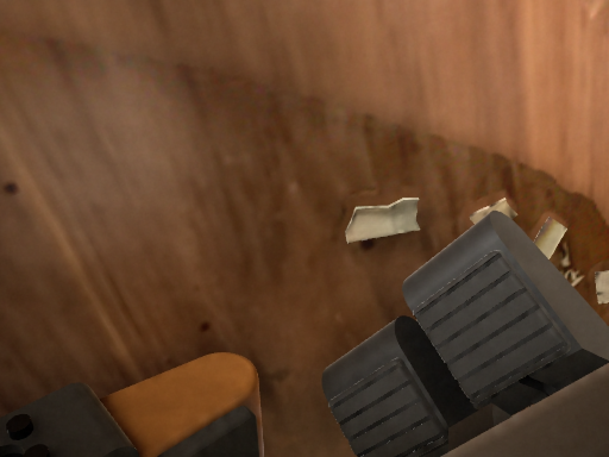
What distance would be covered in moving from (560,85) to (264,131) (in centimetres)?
7.4

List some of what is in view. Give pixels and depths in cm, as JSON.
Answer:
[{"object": "bent beige scrap", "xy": [382, 224], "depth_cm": 12.9}]

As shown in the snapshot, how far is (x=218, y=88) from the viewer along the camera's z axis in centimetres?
10.4

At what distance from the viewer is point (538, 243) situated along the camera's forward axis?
5.97 inches

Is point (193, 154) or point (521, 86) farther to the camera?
point (521, 86)

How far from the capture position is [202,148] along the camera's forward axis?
0.353 ft

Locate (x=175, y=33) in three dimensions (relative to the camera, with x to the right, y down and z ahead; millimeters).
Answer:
(-22, -33, 98)

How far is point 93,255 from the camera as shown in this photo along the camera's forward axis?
0.107 metres

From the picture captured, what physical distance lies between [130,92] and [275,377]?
0.073m

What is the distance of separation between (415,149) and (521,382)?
5.3 cm

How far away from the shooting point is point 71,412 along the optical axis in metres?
0.098

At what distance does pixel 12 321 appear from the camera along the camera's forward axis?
0.348 feet

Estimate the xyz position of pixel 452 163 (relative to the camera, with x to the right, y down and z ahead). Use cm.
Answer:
(3.4, -1.5, 13.3)

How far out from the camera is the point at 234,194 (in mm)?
114

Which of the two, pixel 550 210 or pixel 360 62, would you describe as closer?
pixel 360 62

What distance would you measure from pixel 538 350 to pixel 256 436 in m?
0.054

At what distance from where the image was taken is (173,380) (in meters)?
0.113
